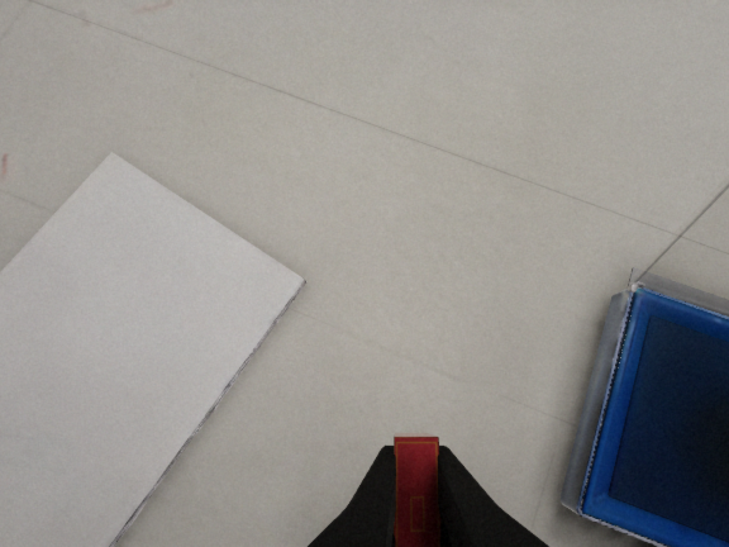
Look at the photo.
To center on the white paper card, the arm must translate left.
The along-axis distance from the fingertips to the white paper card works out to 6 centimeters.
